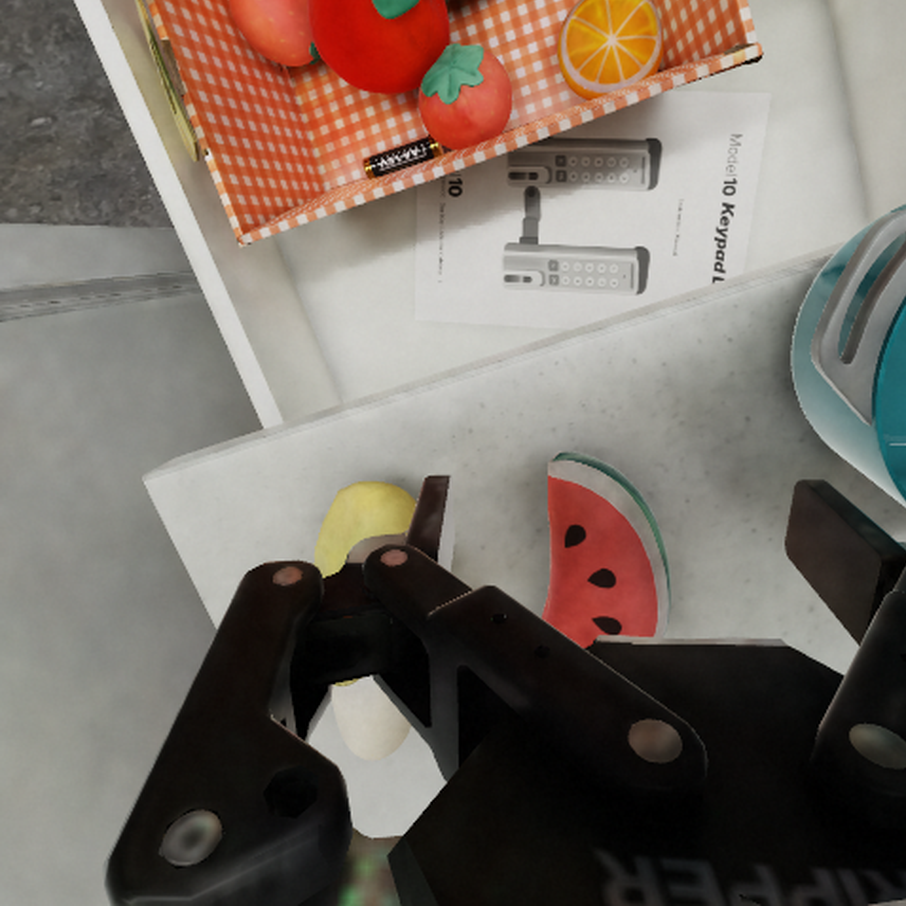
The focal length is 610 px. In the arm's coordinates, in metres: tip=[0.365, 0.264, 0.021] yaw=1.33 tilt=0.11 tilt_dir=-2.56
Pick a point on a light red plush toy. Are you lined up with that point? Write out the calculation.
Light red plush toy: at (461, 112)
Spot straight below the gripper: (590, 404)
Error right in the picture ≈ -0.071 m
Error up in the picture ≈ 0.138 m
Picture right, in the arm's axes = (cos(yaw), sin(yaw)) = (cos(1.33), sin(1.33)) = (0.238, 0.971)
Picture up, in the arm's axes = (-sin(yaw), cos(yaw)) = (-0.971, 0.238)
Move = error right * picture right + error up * picture up = -0.071 * (0.238, 0.971) + 0.138 * (-0.971, 0.238) = (-0.151, -0.036) m
Goal = tip + move = (0.365, 0.264) + (-0.151, -0.036) = (0.214, 0.228) m
Length of the move = sqrt((-0.151)^2 + (-0.036)^2) = 0.155 m
Lined up (within 0.02 m)? 0.155 >= 0.02, so no
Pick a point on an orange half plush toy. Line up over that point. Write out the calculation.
Orange half plush toy: at (590, 63)
Spot straight below the gripper: (590, 404)
Error right in the picture ≈ -0.001 m
Error up in the picture ≈ 0.162 m
Picture right, in the arm's axes = (cos(yaw), sin(yaw)) = (cos(1.33), sin(1.33)) = (0.238, 0.971)
Picture up, in the arm's axes = (-sin(yaw), cos(yaw)) = (-0.971, 0.238)
Move = error right * picture right + error up * picture up = -0.001 * (0.238, 0.971) + 0.162 * (-0.971, 0.238) = (-0.158, 0.038) m
Goal = tip + move = (0.365, 0.264) + (-0.158, 0.038) = (0.207, 0.302) m
Length of the move = sqrt((-0.158)^2 + 0.038^2) = 0.163 m
Lined up to begin with (within 0.02 m)? 0.163 >= 0.02, so no
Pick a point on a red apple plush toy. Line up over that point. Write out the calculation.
Red apple plush toy: at (370, 19)
Spot straight below the gripper: (590, 404)
Error right in the picture ≈ -0.112 m
Error up in the picture ≈ 0.176 m
Picture right, in the arm's axes = (cos(yaw), sin(yaw)) = (cos(1.33), sin(1.33)) = (0.238, 0.971)
Picture up, in the arm's axes = (-sin(yaw), cos(yaw)) = (-0.971, 0.238)
Move = error right * picture right + error up * picture up = -0.112 * (0.238, 0.971) + 0.176 * (-0.971, 0.238) = (-0.198, -0.067) m
Goal = tip + move = (0.365, 0.264) + (-0.198, -0.067) = (0.167, 0.197) m
Length of the move = sqrt((-0.198)^2 + (-0.067)^2) = 0.209 m
Lined up to begin with (within 0.02 m)? 0.209 >= 0.02, so no
